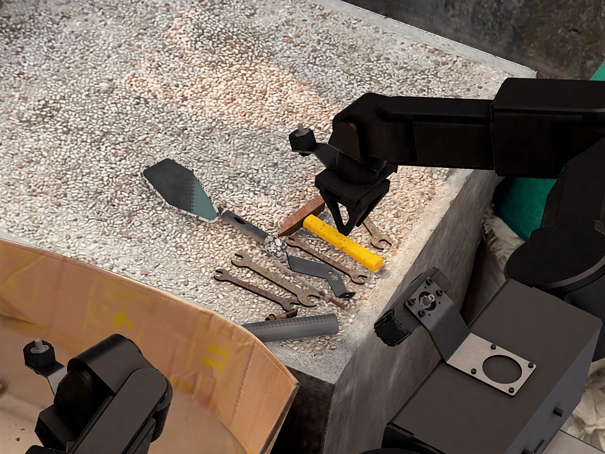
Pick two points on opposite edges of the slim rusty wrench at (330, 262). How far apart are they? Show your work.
Actual span ≈ 10.4 cm
Endpoints: (291, 242), (358, 277)
Span in pixels = √((358 − 291)² + (277 − 242)²) = 76 px
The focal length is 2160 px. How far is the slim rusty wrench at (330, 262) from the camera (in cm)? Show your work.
Depth = focal length × actual span / span in pixels = 2160 × 10.4 / 76 = 295.6 cm
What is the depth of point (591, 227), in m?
2.326
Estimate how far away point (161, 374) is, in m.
2.219
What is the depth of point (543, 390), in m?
2.134
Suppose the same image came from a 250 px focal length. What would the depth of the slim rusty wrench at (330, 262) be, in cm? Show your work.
Depth = focal length × actual span / span in pixels = 250 × 10.4 / 76 = 34.2 cm
